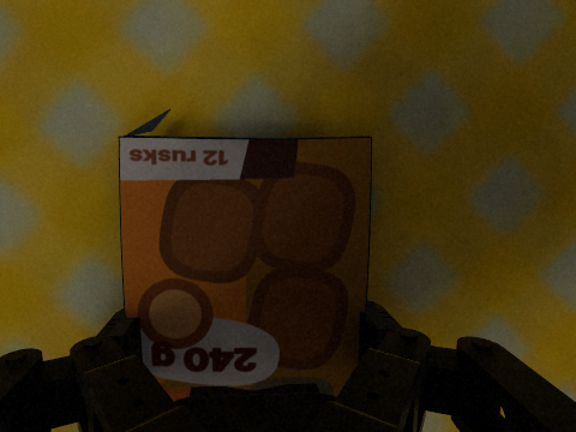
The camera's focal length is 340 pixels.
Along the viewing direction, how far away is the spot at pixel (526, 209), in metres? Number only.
0.175

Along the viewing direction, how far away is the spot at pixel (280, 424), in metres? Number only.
0.070

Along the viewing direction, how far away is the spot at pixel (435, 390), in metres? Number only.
0.102

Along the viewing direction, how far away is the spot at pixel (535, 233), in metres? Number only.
0.177

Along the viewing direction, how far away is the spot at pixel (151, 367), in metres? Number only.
0.118

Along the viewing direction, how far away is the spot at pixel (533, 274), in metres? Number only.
0.180

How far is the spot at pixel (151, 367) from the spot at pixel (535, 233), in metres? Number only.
0.183

